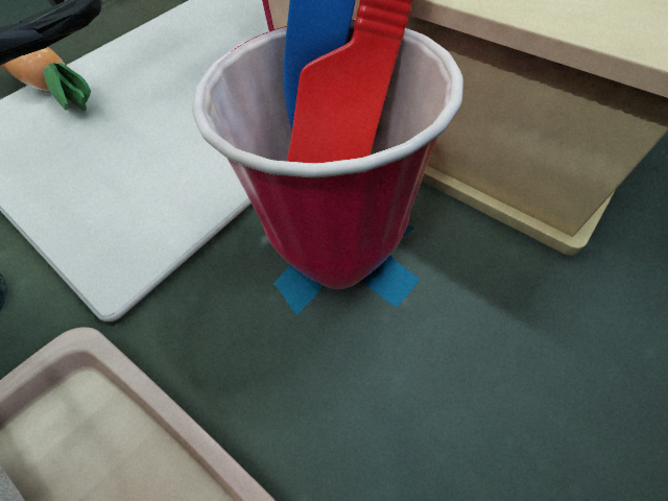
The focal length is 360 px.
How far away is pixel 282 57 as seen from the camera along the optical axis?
16.5 centimetres

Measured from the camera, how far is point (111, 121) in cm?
29.9

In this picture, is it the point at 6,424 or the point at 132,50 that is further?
the point at 132,50

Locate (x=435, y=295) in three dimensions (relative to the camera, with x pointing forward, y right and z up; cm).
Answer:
(20.5, 5.8, -2.6)

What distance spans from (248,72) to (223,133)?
3.4cm

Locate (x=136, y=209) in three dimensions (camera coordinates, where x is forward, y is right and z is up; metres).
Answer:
(0.246, -0.136, 0.028)

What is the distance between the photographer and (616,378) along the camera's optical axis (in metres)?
0.176

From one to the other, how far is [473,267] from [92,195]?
10.39 inches

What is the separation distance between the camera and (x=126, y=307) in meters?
0.207

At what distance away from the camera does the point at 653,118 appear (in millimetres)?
146

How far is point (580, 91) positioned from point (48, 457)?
296mm

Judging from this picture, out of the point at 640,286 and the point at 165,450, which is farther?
the point at 640,286

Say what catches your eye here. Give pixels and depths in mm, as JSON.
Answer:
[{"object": "red cup", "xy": [352, 243], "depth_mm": 156}]

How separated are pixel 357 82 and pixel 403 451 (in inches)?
6.59

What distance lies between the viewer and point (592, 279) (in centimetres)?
20.5

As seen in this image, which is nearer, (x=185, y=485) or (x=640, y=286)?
(x=185, y=485)

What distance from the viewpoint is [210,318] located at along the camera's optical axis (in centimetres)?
20.5

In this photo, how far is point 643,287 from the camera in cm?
20.0
